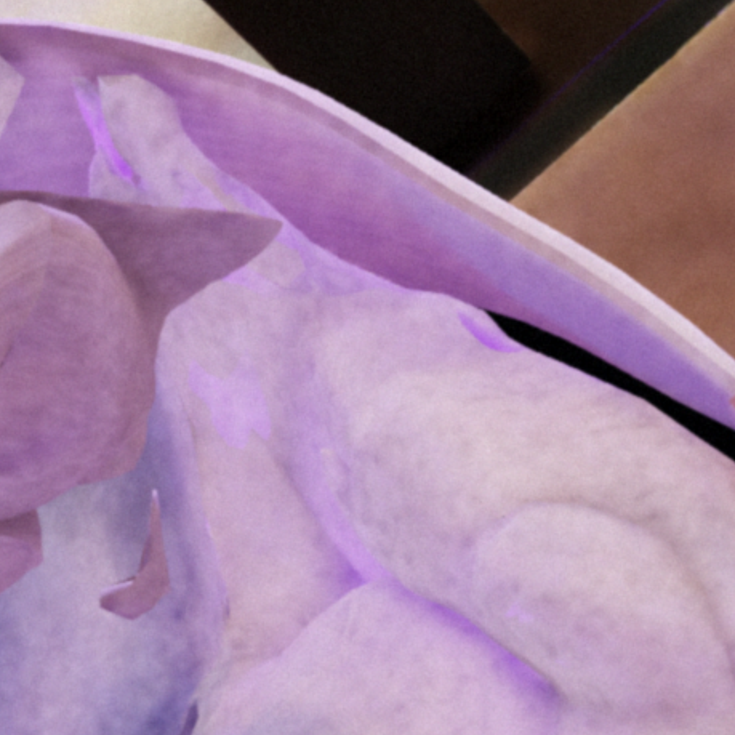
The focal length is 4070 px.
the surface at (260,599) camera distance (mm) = 955
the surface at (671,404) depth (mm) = 1000
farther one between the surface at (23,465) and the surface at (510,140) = surface at (510,140)
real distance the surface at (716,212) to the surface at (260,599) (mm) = 364
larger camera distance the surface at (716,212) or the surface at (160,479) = surface at (716,212)
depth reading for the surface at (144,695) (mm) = 970
